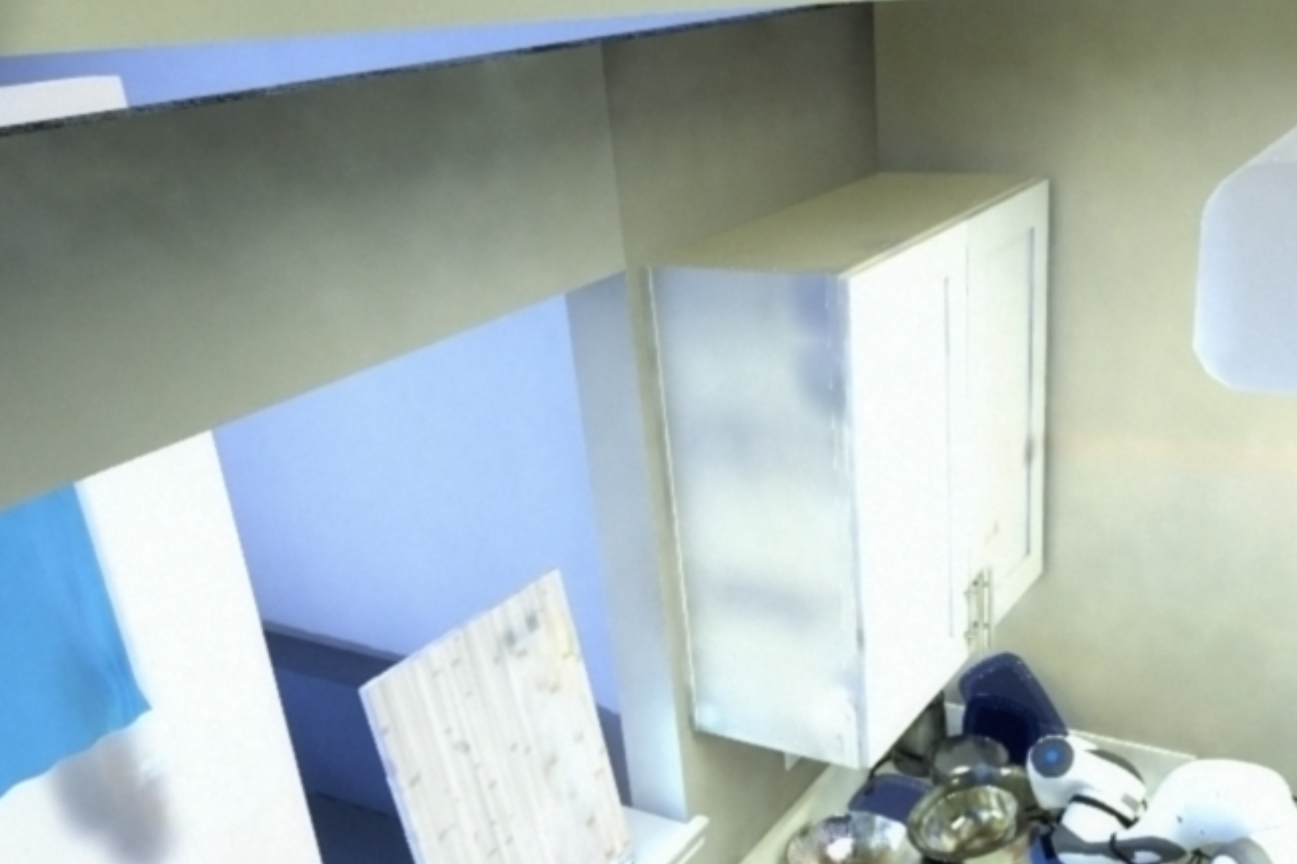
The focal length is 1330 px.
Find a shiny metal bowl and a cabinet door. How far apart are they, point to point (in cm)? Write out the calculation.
Shiny metal bowl: at (865, 858), depth ~ 259.1 cm
Cabinet door: at (993, 466), depth ~ 233.6 cm
Gap across the image ~ 76.9 cm
Depth gap = 259.1 - 233.6 = 25.5 cm
Distance = sqrt(gap across the image**2 + depth gap**2) = sqrt(76.9**2 + 25.5**2) = 81.0 cm
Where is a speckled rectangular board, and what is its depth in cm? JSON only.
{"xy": [514, 768], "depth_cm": 193.4}
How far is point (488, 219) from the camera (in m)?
1.615
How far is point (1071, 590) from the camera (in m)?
2.644
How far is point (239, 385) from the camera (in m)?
1.343
